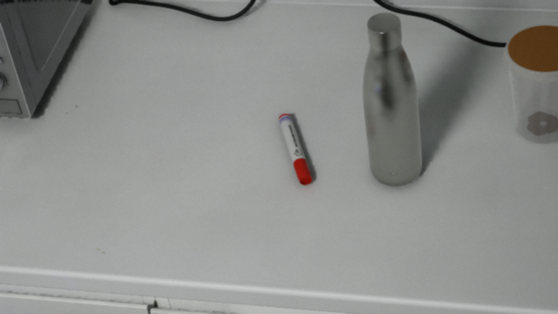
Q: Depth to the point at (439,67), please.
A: 1.88 m.
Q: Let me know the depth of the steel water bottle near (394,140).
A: 1.65 m.
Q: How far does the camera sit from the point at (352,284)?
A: 1.60 m.
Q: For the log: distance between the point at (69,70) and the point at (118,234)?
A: 0.37 m.
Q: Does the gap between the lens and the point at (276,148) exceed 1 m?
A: Yes.
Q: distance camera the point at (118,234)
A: 1.71 m.
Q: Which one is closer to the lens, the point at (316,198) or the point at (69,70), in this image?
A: The point at (316,198).
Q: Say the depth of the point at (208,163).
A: 1.79 m.
